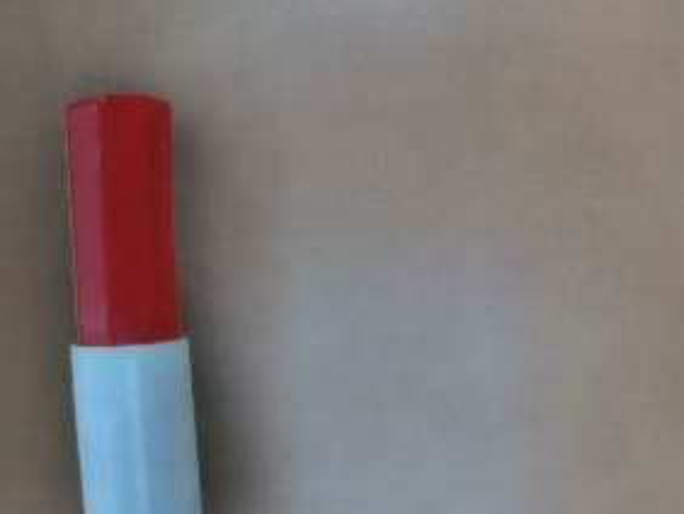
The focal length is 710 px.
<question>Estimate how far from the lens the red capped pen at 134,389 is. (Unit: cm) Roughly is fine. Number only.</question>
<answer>9</answer>
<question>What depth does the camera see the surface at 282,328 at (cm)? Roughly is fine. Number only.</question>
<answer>11</answer>
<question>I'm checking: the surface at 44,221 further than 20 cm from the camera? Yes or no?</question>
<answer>No.</answer>
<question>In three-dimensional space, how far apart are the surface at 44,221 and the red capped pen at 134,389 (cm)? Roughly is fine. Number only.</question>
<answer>3</answer>
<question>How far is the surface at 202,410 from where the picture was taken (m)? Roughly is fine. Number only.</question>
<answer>0.11</answer>
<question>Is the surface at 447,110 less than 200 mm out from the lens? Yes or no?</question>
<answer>Yes.</answer>
